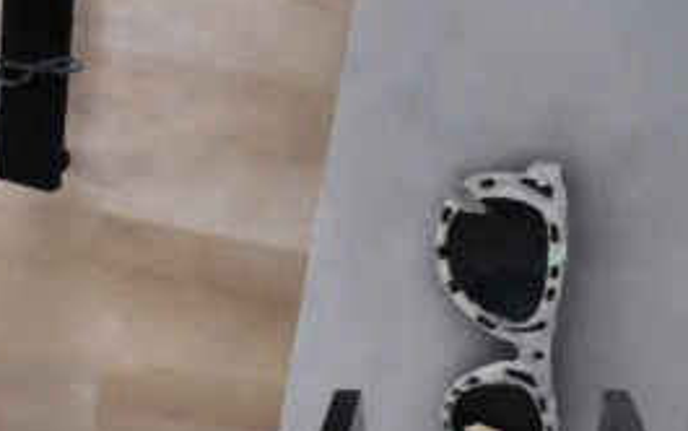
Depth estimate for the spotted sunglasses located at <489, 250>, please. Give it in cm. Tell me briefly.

19.1 cm.

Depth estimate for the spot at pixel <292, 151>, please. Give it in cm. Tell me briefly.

83.0 cm.

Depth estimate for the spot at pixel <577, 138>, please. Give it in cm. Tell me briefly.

18.5 cm.

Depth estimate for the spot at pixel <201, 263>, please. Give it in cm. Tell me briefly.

90.9 cm.

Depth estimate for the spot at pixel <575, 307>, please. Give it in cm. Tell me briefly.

20.2 cm.

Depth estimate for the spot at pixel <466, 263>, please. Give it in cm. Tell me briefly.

19.6 cm.

